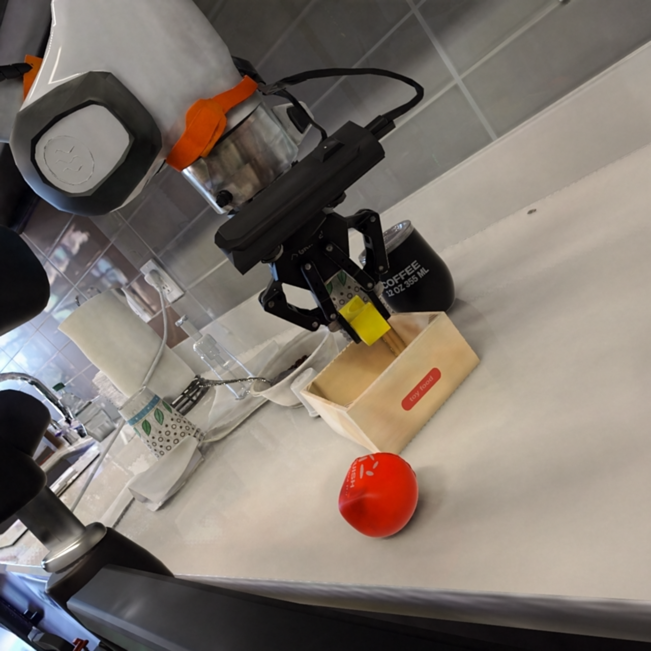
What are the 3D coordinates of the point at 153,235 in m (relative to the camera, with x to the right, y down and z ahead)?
(-0.405, -0.211, 1.182)

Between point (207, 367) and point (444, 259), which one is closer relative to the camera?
point (444, 259)

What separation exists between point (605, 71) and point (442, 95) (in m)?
0.205

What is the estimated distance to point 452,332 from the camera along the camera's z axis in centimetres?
47.0

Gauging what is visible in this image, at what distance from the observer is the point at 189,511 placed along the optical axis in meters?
0.669

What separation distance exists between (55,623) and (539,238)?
1.831 meters

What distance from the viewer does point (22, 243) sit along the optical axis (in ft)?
0.530

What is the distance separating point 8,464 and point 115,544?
0.163 ft

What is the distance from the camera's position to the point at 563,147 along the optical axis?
675 mm

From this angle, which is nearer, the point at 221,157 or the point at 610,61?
the point at 221,157

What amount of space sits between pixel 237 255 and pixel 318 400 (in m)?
0.203

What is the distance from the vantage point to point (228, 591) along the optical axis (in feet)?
0.402

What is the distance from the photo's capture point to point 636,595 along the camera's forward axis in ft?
0.756

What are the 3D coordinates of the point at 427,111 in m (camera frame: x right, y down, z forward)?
(0.151, -0.315, 0.739)

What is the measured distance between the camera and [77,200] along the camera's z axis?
0.368 meters

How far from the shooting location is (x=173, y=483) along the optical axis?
74.7 centimetres

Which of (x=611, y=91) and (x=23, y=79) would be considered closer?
(x=23, y=79)
